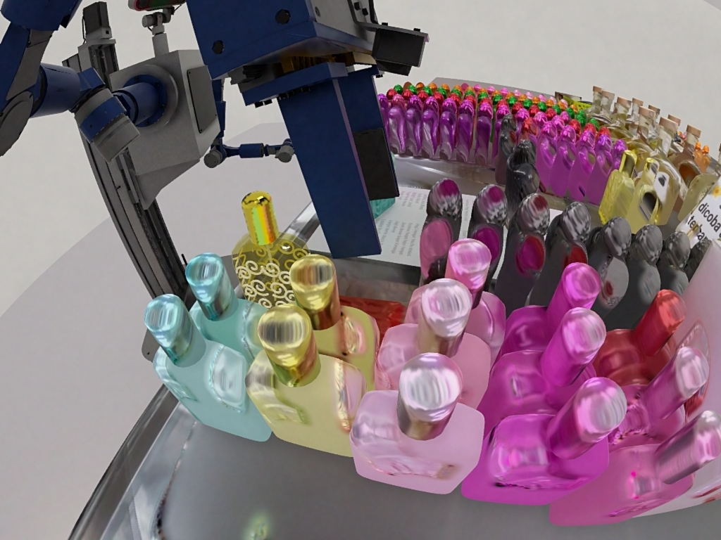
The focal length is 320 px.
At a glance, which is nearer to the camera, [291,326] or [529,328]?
[291,326]

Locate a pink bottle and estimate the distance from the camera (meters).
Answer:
(393, 444), 0.117 meters

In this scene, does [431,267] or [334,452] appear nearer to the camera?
[334,452]

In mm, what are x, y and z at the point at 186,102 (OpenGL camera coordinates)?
(-382, 370, -577)

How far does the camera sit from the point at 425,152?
1.797 ft

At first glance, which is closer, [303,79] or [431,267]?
[303,79]

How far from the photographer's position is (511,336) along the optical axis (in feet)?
0.527

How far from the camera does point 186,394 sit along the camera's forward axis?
0.517 feet

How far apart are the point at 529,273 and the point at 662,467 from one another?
14.8 cm

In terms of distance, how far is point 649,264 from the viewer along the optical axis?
0.559 feet

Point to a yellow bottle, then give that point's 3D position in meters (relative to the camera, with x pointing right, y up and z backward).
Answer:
(325, 401), at (-0.015, -0.058, -0.133)

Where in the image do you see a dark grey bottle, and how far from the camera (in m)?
(526, 272), 0.199 m

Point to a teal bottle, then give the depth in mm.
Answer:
(213,375), 141 mm

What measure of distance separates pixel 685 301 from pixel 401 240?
10.91 inches

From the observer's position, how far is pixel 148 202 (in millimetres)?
774

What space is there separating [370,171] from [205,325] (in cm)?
14.7

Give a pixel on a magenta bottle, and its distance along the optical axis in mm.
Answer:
[562,460], 97 mm

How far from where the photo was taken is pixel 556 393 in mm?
124

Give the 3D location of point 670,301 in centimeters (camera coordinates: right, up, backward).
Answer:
(15.5, -1.6, -10.9)

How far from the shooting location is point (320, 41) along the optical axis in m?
0.093

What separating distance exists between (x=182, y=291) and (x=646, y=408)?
1215 millimetres

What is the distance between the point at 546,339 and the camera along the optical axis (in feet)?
0.489
